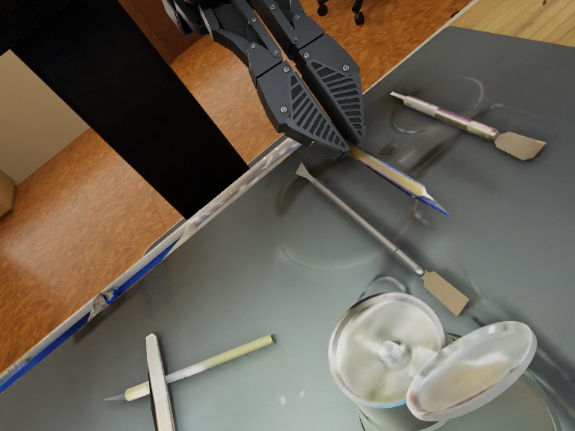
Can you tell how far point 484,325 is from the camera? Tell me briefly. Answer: Point 484,325 sits 209 millimetres from the camera.
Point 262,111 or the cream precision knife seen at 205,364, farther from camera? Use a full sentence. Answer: In terms of distance to the camera, between point 262,111 and the cream precision knife seen at 205,364 the larger belongs to point 262,111.
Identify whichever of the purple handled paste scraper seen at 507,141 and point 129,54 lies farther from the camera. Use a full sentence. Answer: Ranking the purple handled paste scraper seen at 507,141 and point 129,54 by depth, the farther comes out as point 129,54.
